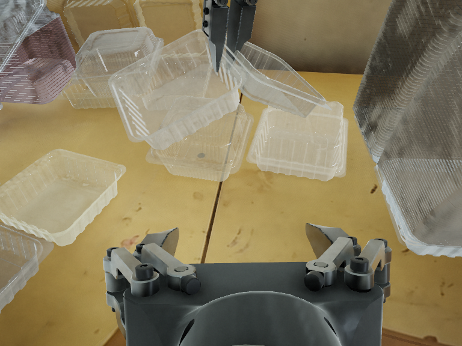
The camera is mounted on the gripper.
What horizontal-and-vertical displacement aligns the gripper with pixel <219, 51> in cm?
left by 1.7 cm, up by 13.3 cm
I need to line up with the clear plastic container near <165, 98>. How far sideways in cm?
left by 6.9 cm
Pixel <240, 44> within 11 cm of the fingers' ends? Reply YES or NO.
NO
